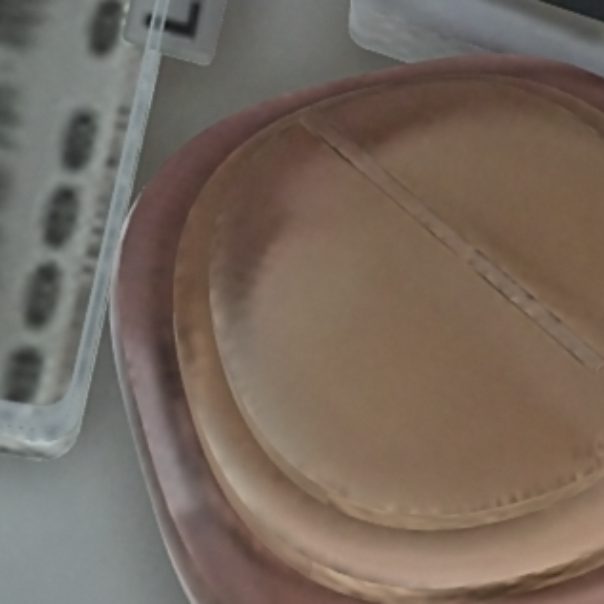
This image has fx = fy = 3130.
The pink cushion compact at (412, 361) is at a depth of 31.8 centimetres.
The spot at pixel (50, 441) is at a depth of 33.8 centimetres.
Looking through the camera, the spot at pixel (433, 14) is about 36.5 centimetres away.
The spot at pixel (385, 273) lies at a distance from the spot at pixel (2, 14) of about 6.9 centimetres.
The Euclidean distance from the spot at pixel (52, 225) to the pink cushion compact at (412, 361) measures 5.4 centimetres.
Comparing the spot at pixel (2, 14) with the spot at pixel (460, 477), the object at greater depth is the spot at pixel (2, 14).
